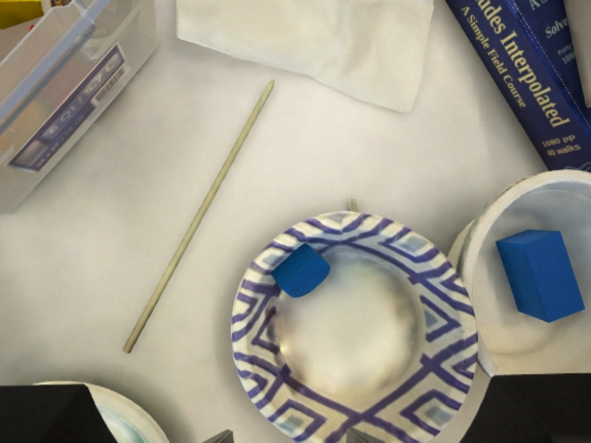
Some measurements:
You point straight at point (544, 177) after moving 6.4 inches to the right and 3.4 inches up.
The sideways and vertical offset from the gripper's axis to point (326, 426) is 1.0 inches to the right and 2.5 inches down.
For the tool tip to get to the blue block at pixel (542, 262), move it 7.2 inches to the right, 0.9 inches up and 4.7 inches forward.
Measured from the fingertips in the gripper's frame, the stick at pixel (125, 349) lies 4.3 inches to the left, 1.1 inches down and 3.4 inches forward.
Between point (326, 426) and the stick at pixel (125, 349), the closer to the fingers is point (326, 426).
